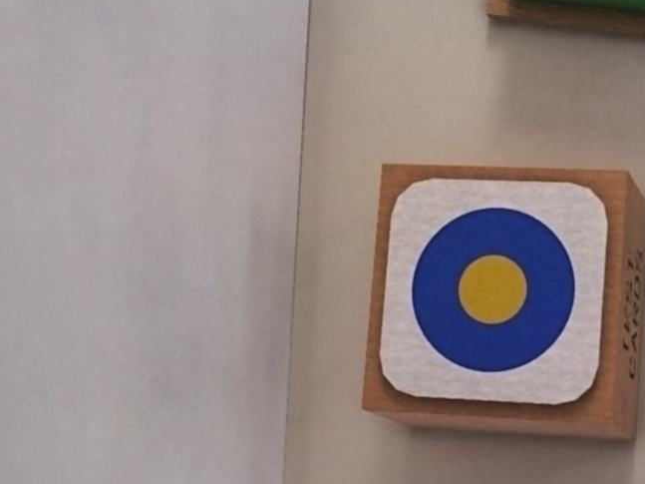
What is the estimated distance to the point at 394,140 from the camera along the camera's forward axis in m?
1.20

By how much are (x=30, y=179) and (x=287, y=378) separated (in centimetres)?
38.0

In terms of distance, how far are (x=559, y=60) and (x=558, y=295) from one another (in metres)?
0.20

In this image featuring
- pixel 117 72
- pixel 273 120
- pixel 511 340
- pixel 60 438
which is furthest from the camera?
pixel 273 120

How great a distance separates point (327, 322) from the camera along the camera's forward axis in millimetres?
1187

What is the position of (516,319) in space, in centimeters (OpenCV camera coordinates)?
(10.6, 4.3, 104.3)

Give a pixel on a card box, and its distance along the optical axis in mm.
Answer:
(624, 329), 1055 mm

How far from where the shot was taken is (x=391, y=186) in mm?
1081

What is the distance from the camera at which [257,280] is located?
113.1 centimetres

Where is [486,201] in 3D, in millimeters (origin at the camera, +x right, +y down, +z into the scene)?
(91, -23, 1060)

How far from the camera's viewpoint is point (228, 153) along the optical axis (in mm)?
1083

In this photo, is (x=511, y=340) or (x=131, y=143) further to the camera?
(x=511, y=340)

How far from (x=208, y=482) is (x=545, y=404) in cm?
18.9

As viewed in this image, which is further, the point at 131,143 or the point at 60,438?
the point at 131,143

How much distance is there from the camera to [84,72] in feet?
2.93

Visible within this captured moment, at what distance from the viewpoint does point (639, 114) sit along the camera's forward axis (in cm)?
115.5

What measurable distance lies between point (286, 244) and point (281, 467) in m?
0.14

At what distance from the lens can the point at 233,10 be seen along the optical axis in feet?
3.58
